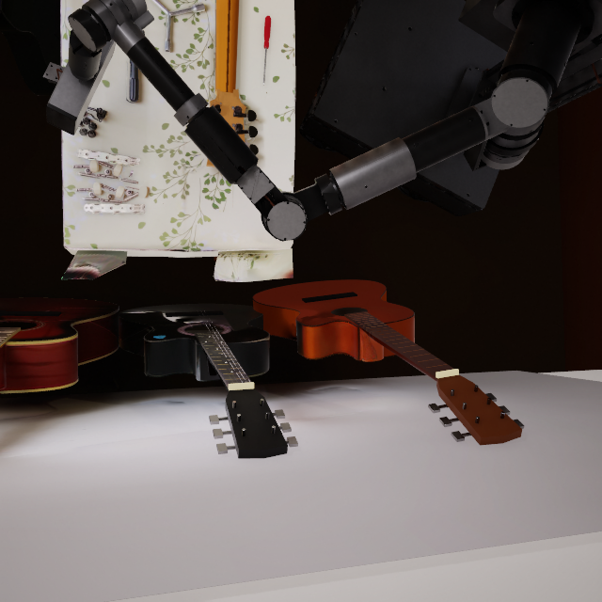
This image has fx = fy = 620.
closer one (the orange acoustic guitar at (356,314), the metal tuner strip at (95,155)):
the metal tuner strip
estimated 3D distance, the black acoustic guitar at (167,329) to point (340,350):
42 cm
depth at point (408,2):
166 cm
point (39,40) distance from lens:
148 cm
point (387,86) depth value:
163 cm
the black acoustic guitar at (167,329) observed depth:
150 cm
